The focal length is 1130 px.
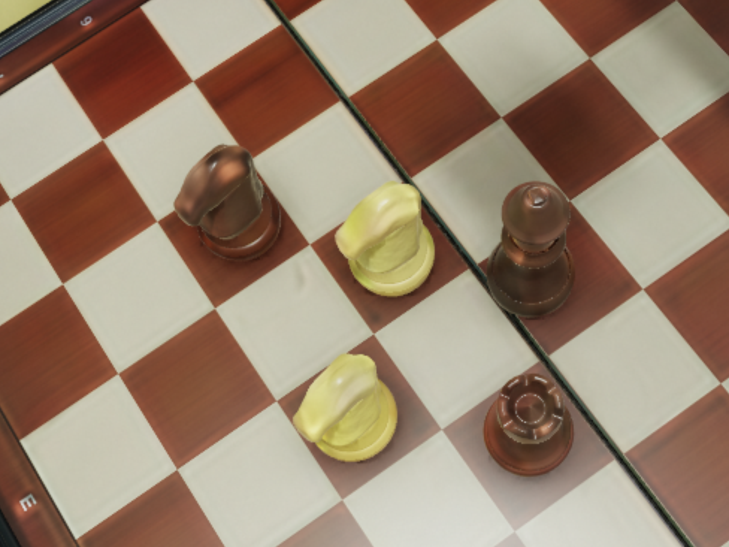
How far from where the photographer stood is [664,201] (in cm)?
33.7

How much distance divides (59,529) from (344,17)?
18.3 cm

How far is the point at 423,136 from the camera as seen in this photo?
0.353 metres

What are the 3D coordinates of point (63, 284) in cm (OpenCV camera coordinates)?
(-9.3, 0.3, 35.2)

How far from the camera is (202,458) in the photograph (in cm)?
32.9

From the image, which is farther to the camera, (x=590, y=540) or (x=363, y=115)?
(x=363, y=115)

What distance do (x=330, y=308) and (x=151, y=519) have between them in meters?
0.080

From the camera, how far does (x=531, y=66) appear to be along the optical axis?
357 mm

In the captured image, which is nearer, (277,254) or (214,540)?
(214,540)

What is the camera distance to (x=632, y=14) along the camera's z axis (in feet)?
1.178

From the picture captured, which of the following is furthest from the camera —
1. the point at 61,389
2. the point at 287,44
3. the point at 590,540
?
the point at 287,44

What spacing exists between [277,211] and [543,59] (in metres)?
0.098

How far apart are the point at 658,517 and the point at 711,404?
3.6 cm

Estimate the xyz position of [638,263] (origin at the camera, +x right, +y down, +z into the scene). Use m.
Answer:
(0.081, -0.003, 0.332)

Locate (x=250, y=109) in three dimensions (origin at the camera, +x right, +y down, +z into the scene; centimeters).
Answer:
(-3.7, -5.2, 36.3)

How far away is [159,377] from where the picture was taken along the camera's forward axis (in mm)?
338

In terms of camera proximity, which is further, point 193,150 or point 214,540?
point 193,150

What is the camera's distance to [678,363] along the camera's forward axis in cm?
32.1

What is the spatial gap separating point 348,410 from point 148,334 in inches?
3.22

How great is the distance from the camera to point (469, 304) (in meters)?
0.334

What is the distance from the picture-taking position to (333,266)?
34.3cm

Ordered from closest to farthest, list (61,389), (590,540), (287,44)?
(590,540)
(61,389)
(287,44)

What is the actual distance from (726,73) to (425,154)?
97 mm
